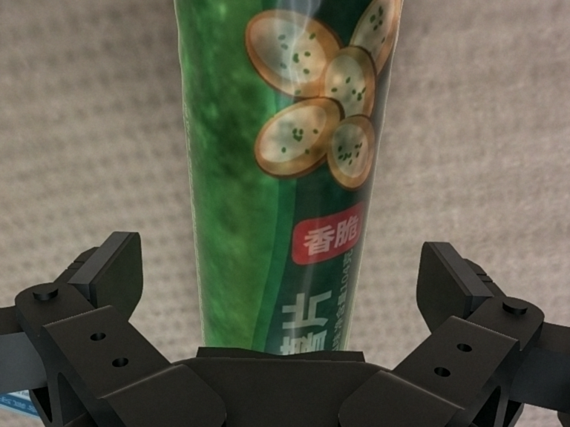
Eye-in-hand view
Operator: Let me check the distance from the spot at (x=366, y=351) to the spot at (x=550, y=138). Report lengths in inches.
Robot: That's roughly 5.9 in.
Operator: Find the distance between the spot at (x=282, y=150) and the camera. Report lengths in inches.
Robot: 5.6 in.
Operator: In this image, is the spot at (x=281, y=240) over 3 in away from the camera?
Robot: yes
Operator: Tell me how far into the scene the spot at (x=433, y=263) sits, measured from the camera. Report lengths in inches.
Robot: About 5.5 in.
Operator: The spot at (x=550, y=138) — depth, in inches?
Robot: Looks like 8.4 in.
Operator: closer to camera: the spot at (x=343, y=170) or the spot at (x=553, y=92)?
Robot: Going with the spot at (x=343, y=170).
Operator: Depth estimate for the spot at (x=366, y=351), please. Report lengths in inches.
Robot: 11.3 in, roughly.
